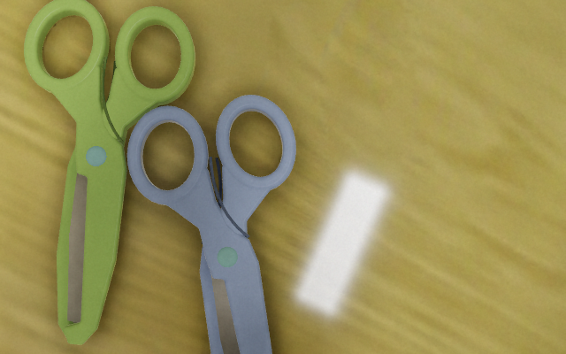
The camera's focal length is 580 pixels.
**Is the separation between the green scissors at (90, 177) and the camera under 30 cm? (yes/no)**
Yes

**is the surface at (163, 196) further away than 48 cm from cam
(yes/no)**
No

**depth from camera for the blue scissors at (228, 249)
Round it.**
21 cm

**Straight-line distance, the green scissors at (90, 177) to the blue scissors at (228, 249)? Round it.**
6 cm

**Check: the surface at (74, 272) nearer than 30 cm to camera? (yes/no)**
Yes

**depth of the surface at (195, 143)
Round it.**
22 cm

